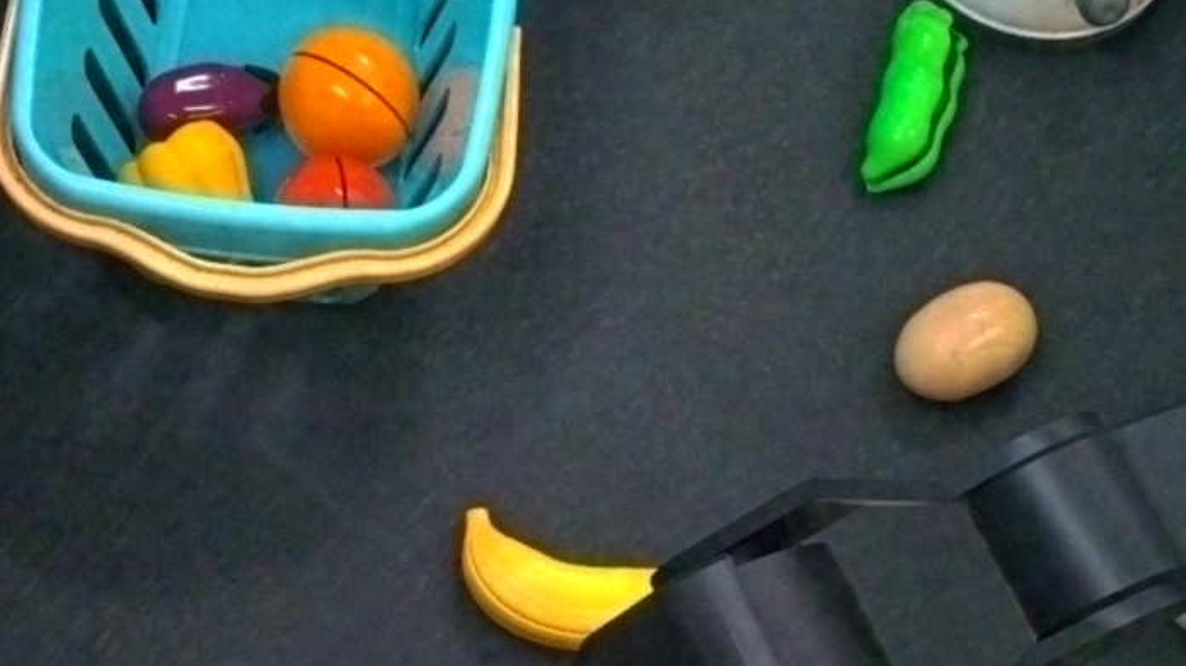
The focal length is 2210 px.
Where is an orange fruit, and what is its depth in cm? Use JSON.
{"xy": [322, 94], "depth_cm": 88.5}
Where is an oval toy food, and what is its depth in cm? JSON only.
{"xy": [978, 343], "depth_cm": 87.0}
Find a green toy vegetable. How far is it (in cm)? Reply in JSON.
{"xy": [927, 70], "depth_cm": 91.9}
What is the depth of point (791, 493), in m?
0.541
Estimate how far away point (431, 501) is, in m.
0.888
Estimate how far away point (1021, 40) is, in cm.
95.1
